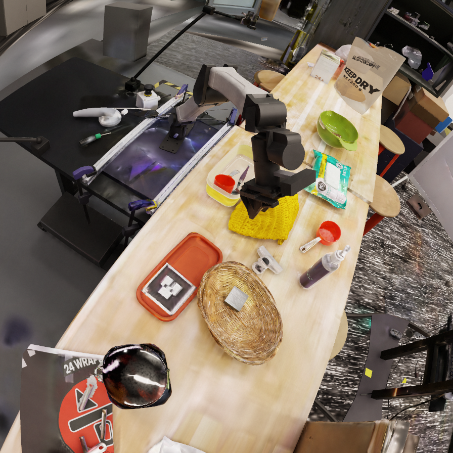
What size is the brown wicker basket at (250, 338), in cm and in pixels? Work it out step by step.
Actual size ≈ 22.9 cm
Edges: (209, 268), (268, 353)
Size in pixels = √((268 - 209)² + (353 - 268)²) = 103 px
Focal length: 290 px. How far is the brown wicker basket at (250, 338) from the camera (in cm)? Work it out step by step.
Depth = focal length × actual size / size in pixels = 290 × 22.9 / 103 = 64.5 cm
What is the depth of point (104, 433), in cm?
43.4
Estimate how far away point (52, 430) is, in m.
0.396
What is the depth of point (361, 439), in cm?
33.6
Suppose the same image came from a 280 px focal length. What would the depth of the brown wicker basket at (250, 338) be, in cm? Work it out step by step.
Depth = focal length × actual size / size in pixels = 280 × 22.9 / 103 = 62.3 cm
